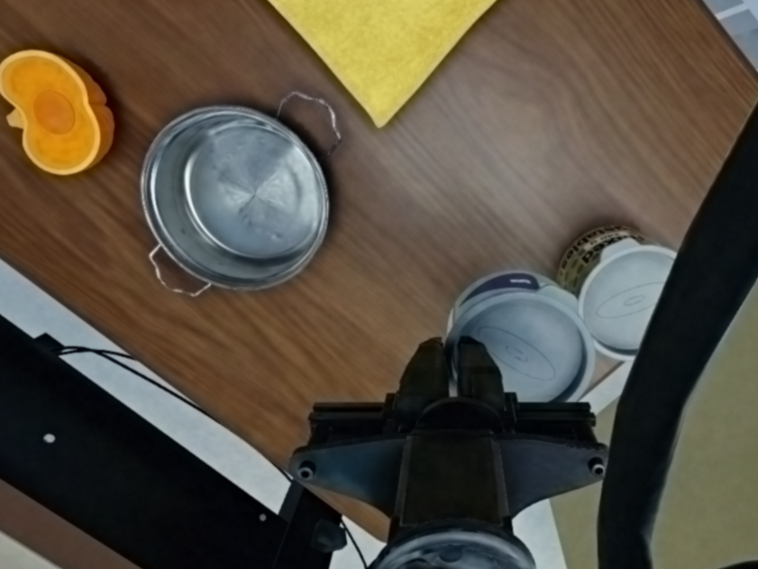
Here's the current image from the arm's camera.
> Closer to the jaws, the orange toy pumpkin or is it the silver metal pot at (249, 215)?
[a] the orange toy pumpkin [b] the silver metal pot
b
